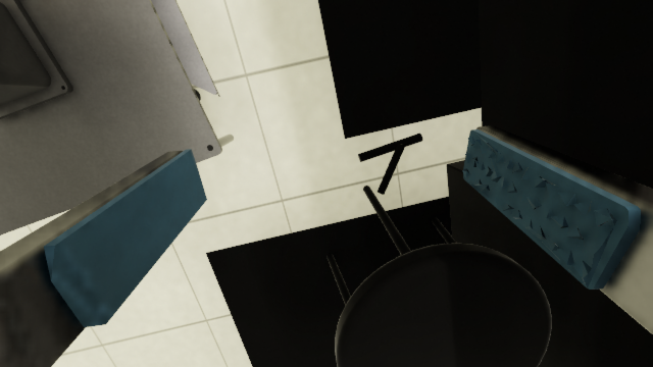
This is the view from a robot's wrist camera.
I want to know how far the spot at (512, 271) is from the camera. 18.8 in.
I want to know how far the spot at (565, 362) is from the camera. 22.6 in.
I want to know how far the stool near (469, 294) is from the camera. 19.0 in.
I want to know how far the spot at (438, 220) is from the camera. 36.8 in.
I want to know how far the spot at (525, 134) is from the camera. 27.8 in.
